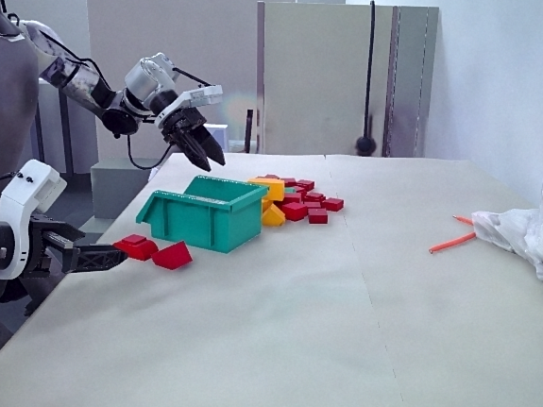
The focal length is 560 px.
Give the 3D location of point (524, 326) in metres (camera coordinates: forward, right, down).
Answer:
(0.638, 0.293, 0.142)

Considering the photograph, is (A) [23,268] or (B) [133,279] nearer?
(A) [23,268]

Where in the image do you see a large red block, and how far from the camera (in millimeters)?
[168, 258], 778 millimeters

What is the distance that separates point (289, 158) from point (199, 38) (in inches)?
50.38

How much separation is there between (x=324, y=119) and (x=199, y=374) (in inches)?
56.74

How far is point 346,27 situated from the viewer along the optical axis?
5.919 ft

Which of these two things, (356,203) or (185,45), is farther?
(185,45)

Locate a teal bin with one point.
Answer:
(212, 211)

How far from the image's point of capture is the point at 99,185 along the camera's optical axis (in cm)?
250.5

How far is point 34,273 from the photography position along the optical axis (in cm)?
59.7

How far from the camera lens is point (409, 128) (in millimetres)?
1889

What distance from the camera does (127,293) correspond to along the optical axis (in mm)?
714

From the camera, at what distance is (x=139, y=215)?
2.912ft

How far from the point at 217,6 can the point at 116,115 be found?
161.0 cm

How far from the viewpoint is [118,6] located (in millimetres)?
2497

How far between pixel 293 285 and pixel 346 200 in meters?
0.402

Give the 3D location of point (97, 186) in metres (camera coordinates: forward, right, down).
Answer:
(2.507, -0.757, -0.074)

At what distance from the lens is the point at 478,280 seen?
75.4cm

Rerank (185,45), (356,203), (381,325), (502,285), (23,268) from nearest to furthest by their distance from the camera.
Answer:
(23,268)
(381,325)
(502,285)
(356,203)
(185,45)
